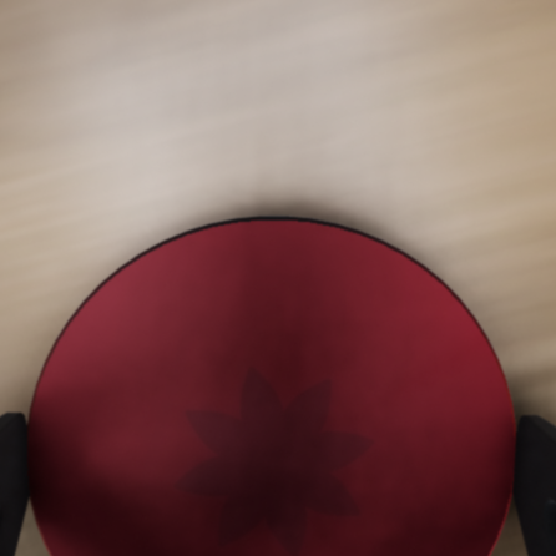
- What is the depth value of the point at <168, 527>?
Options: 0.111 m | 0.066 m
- 0.111 m
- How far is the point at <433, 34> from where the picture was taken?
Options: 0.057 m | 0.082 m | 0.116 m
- 0.116 m
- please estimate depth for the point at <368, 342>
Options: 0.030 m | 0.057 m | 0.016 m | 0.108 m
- 0.108 m
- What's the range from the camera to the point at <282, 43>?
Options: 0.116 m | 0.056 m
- 0.116 m
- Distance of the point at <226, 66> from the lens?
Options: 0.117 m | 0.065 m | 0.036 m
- 0.117 m
